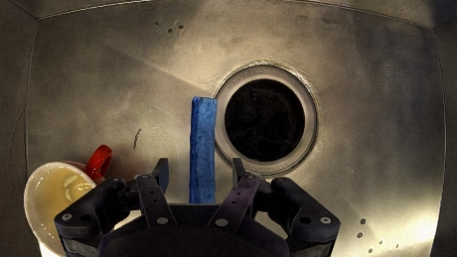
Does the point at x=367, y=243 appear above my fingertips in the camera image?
no
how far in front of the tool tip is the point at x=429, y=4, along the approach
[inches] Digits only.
1.1
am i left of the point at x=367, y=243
yes
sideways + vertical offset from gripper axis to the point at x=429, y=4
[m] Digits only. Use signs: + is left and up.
(-0.273, 0.180)
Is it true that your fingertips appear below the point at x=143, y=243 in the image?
no
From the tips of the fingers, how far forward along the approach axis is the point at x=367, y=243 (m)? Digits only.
0.014
